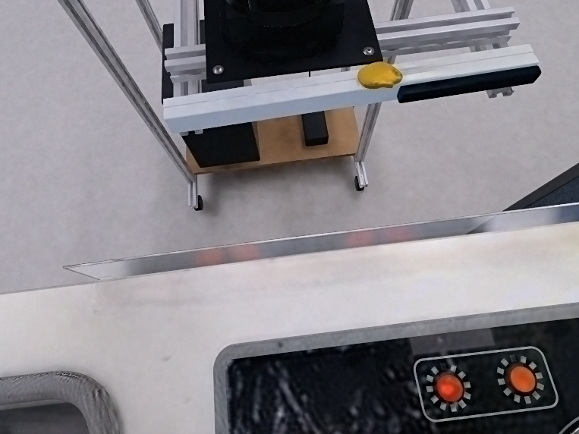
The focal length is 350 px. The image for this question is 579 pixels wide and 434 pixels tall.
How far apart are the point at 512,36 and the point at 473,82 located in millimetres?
1140

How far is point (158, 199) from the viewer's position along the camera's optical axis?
98.1 centimetres

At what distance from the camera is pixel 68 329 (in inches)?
7.91

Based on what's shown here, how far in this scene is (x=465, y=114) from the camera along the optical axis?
1.03 m

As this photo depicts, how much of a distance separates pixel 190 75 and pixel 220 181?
70.0 cm

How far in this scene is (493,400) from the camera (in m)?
0.17

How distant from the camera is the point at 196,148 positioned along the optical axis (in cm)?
82.3

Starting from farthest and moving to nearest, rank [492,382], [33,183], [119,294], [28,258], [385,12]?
1. [385,12]
2. [33,183]
3. [28,258]
4. [119,294]
5. [492,382]

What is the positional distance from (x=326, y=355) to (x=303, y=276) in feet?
0.15

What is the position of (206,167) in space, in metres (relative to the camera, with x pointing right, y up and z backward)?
(-0.216, 0.129, -0.909)

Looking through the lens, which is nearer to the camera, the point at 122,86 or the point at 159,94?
the point at 122,86

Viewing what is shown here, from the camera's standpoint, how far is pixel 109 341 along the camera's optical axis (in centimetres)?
19.8

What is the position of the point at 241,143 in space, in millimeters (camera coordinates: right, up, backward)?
(-113, 173, -826)

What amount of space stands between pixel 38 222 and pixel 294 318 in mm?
1046

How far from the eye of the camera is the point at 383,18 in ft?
3.88

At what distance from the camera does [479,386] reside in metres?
0.18

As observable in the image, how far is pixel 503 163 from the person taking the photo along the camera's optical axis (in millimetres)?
974

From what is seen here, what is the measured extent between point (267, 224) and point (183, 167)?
26.2cm

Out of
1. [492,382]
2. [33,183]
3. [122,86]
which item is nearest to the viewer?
[492,382]

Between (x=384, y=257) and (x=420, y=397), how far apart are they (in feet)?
0.24

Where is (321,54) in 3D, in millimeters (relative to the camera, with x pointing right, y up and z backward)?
(26, 131, -283)

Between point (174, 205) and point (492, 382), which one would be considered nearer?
point (492, 382)

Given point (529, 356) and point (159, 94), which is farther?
point (159, 94)
